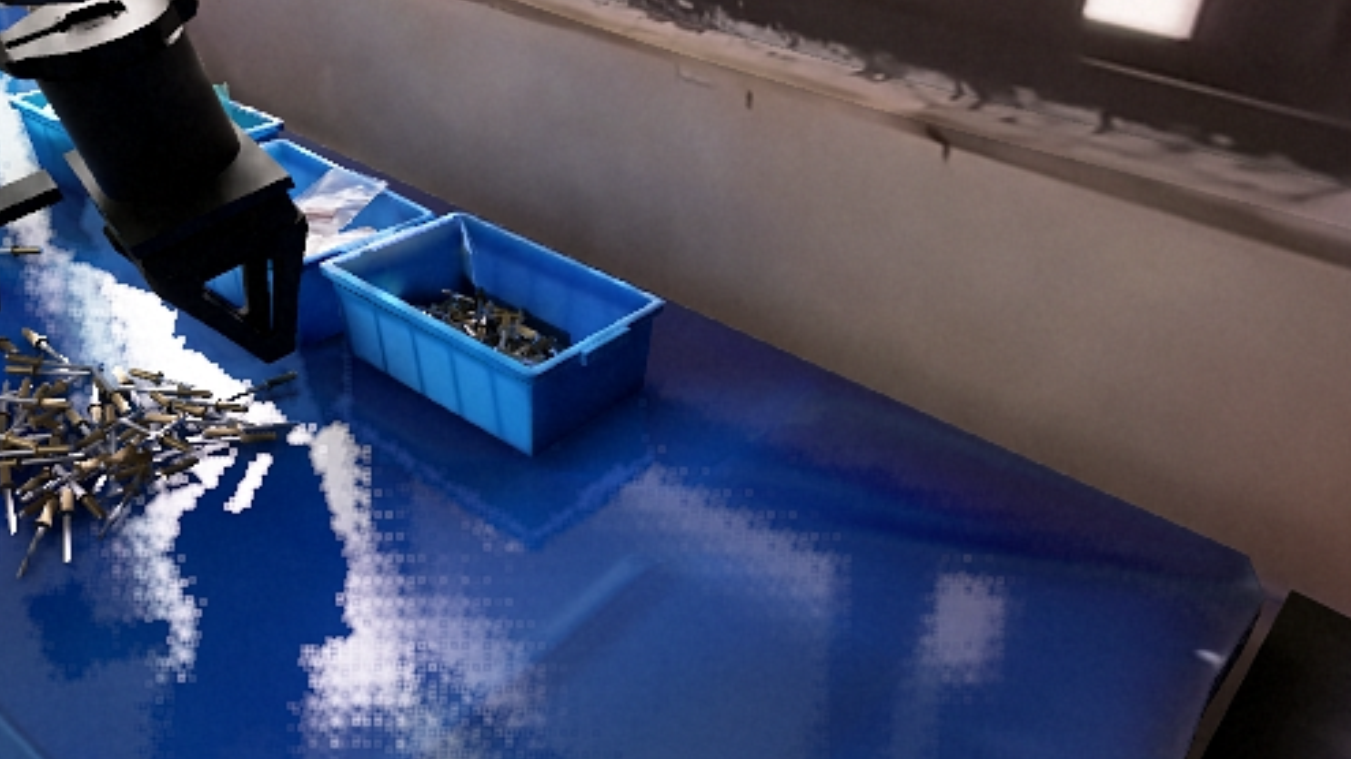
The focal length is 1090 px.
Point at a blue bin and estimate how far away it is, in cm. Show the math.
Pixel: (432, 350)
Opposite edges: (333, 259), (632, 394)
Size in the image = sqrt((632 - 333)^2 + (394 - 259)^2) = 328 px
Real size ≈ 16.5 cm
Depth = focal length * real size / size in the image = 1090 * 16.5 / 328 = 54.8 cm
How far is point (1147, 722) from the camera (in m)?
0.41
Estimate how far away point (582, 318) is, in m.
0.57
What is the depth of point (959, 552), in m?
0.48
